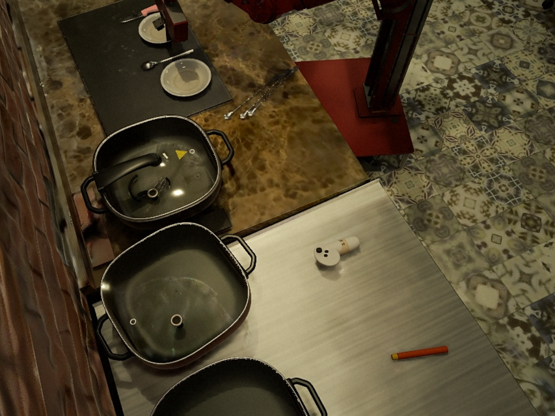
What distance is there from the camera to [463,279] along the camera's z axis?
2049 millimetres

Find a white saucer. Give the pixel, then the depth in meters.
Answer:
(184, 72), 1.495 meters

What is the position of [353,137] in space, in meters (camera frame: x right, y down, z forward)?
(0.331, -0.308, 2.054)

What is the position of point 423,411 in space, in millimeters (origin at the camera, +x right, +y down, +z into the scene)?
(330, 461, 1070)

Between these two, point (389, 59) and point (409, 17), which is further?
point (389, 59)

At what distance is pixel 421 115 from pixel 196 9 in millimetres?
1339

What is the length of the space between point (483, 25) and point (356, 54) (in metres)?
0.801

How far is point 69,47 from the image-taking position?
5.100 feet

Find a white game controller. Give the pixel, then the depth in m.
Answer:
(343, 245), 1.214 m

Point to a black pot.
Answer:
(177, 216)

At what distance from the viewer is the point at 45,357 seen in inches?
28.55

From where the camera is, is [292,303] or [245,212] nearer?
[292,303]

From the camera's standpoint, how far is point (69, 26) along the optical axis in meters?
1.592

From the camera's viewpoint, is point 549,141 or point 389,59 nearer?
point 389,59

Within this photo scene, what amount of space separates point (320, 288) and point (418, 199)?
1.195m

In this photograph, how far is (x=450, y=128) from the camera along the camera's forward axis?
2.433 m

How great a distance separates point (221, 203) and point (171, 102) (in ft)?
1.299

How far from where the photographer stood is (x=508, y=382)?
3.626 ft

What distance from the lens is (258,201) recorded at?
1.292 m

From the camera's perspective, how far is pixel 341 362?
3.656ft
